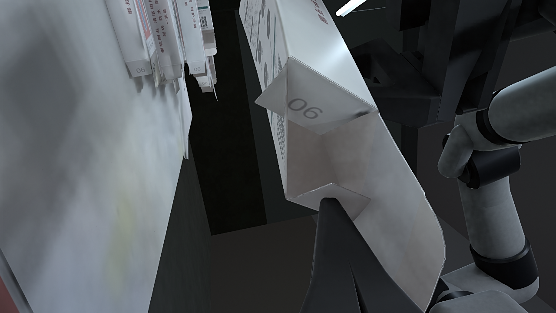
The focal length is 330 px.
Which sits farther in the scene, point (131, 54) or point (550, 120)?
point (131, 54)

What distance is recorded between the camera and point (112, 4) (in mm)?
350

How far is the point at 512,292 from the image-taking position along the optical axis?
54.6 cm

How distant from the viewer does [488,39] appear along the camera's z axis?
14.2cm

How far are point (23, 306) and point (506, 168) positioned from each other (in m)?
0.517

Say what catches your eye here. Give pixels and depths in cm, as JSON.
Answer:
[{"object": "box", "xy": [195, 68], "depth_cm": 51.1}]

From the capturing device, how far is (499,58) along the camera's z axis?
0.148m

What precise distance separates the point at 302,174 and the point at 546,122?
0.895 feet

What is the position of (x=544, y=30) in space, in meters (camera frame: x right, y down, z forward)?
(0.122, -0.058, 0.154)

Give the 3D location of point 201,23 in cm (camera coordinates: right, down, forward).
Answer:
(-13.1, -22.7, 57.3)

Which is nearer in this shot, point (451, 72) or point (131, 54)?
point (451, 72)

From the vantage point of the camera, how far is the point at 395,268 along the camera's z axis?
90mm

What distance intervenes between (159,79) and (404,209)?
0.415m

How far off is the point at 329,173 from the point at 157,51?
1.263ft

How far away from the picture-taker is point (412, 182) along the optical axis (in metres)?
0.071

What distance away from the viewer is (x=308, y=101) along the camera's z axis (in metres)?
0.085

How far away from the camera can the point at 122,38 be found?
14.46 inches

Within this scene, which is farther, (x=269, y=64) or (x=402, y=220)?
(x=269, y=64)
